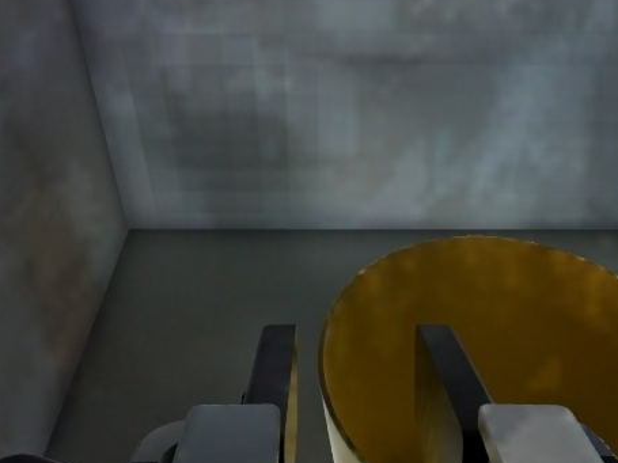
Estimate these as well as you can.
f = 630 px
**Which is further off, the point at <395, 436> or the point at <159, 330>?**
The point at <159, 330>.

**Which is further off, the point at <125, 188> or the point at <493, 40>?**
The point at <125, 188>.

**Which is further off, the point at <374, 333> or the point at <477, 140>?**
The point at <477, 140>.

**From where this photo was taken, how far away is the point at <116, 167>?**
0.273 meters.

